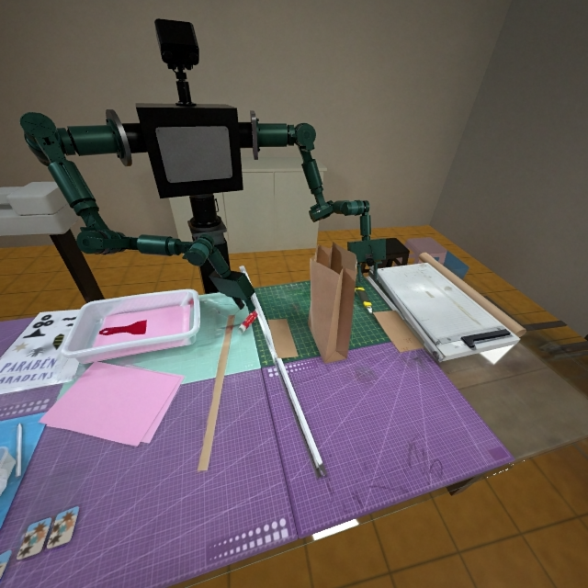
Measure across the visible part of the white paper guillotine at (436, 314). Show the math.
Real size ≈ 56.0 cm
Endpoints: (379, 268), (481, 351)
Size in the image = √((481 − 379)² + (351 − 268)²) = 132 px
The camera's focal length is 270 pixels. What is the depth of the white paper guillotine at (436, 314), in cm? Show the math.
Depth = focal length × real size ÷ size in the image = 270 × 56.0 ÷ 132 = 114.5 cm
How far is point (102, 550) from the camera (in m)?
0.553
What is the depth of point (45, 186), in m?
1.368
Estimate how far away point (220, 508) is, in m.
0.615
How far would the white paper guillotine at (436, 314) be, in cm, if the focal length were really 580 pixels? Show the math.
Depth = focal length × real size ÷ size in the image = 580 × 56.0 ÷ 132 = 246.1 cm
